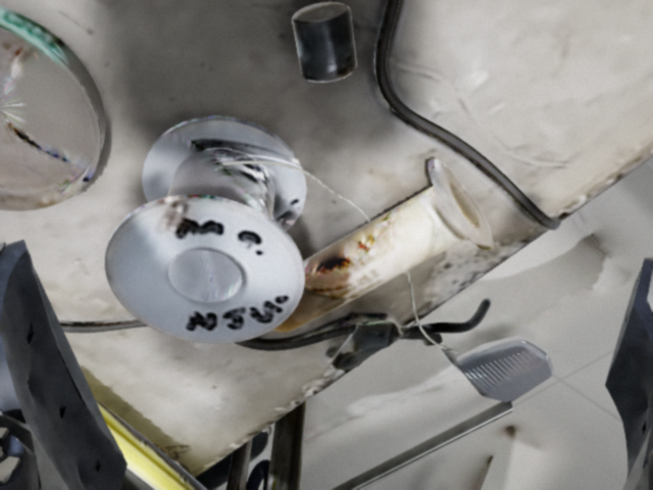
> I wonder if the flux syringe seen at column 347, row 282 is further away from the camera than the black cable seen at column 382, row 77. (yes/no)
yes
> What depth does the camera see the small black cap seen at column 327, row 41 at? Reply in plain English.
In camera coordinates, the small black cap seen at column 327, row 41 has a depth of 16.0 cm.
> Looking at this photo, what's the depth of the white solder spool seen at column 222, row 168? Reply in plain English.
The white solder spool seen at column 222, row 168 appears at a camera distance of 18.6 cm.
